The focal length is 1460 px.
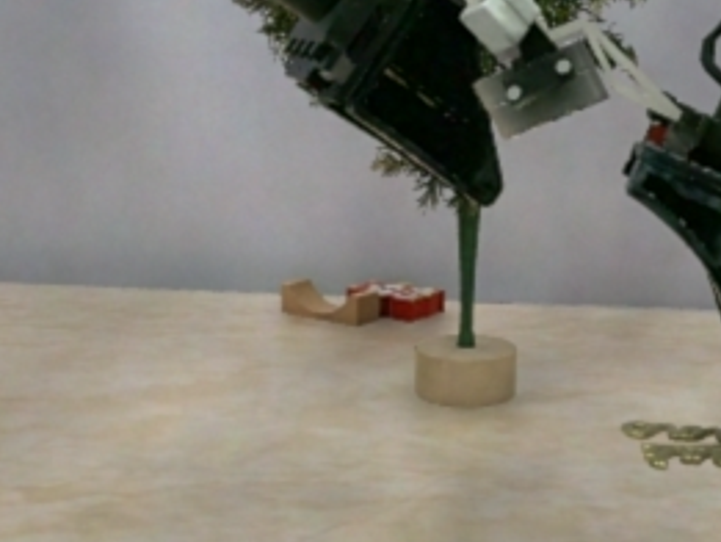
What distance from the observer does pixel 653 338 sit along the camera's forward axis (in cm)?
103.1

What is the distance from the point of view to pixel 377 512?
0.699 metres

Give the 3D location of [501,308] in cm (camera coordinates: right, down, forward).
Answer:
(10.9, 2.9, 112.6)

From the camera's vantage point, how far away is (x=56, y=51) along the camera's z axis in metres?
1.173

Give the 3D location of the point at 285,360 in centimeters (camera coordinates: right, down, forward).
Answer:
(-4.8, 5.9, 97.3)

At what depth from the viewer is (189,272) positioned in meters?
1.190

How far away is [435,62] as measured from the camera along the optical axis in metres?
0.597

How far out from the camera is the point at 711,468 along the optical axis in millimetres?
756

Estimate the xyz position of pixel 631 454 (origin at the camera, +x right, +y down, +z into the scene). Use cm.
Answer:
(14.6, 10.0, 77.9)

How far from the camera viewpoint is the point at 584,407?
0.866 metres

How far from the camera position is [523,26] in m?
0.483

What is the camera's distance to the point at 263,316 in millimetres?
1097
